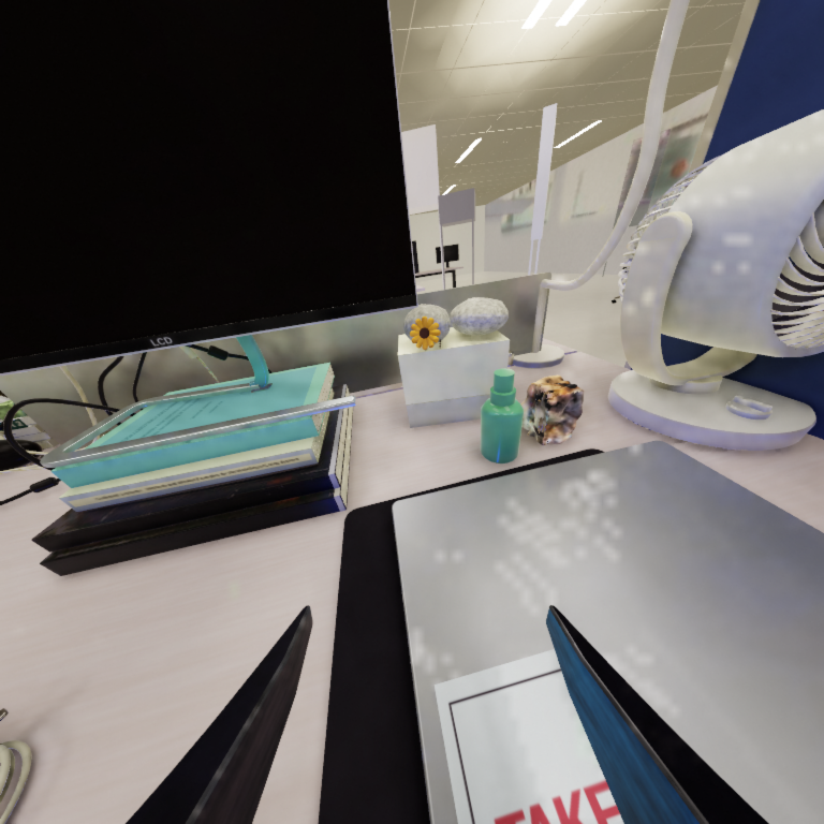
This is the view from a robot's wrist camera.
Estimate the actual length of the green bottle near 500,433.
Best guess, 11.5cm.
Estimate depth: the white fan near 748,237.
20.1cm or so.
